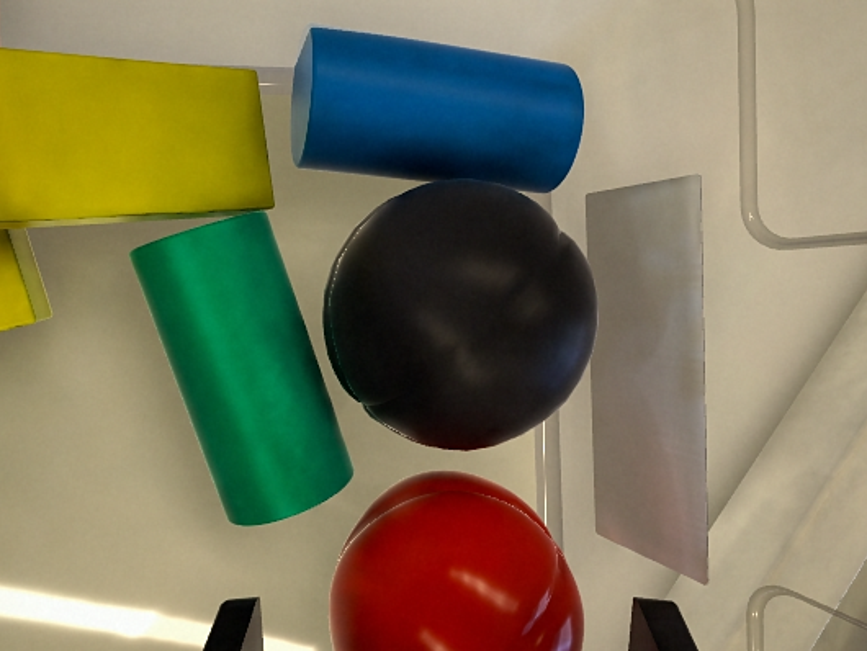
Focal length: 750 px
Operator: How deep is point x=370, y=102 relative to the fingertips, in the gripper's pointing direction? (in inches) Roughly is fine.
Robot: 1 inch
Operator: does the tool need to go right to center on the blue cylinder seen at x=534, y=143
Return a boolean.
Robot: True
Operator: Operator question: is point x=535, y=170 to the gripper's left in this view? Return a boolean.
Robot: False
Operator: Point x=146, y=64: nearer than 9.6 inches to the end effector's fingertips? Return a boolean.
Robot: True
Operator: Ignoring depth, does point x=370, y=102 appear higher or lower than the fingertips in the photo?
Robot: Higher
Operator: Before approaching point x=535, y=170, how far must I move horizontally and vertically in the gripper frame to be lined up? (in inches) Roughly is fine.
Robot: 1 inch right and 3 inches up
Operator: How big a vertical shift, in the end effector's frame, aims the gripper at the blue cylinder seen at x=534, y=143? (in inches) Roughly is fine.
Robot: 4 inches up
